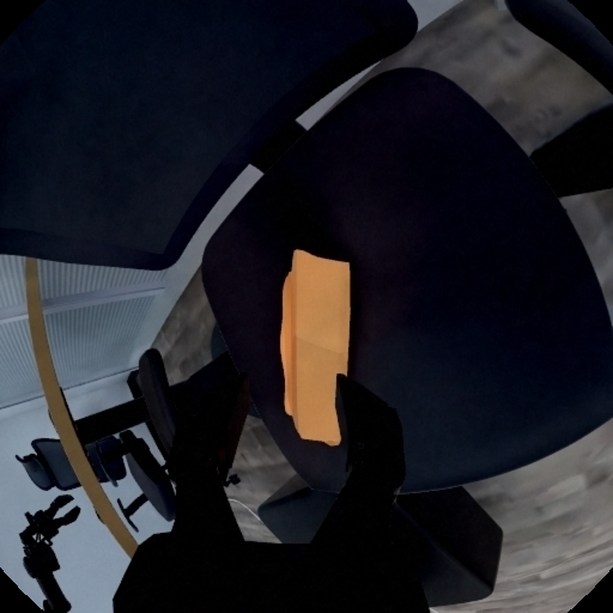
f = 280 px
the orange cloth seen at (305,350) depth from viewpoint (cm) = 28.5
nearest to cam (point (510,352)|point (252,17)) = point (252,17)
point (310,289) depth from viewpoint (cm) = 27.2
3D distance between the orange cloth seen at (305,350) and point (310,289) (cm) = 6.4
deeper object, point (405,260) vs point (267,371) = point (267,371)
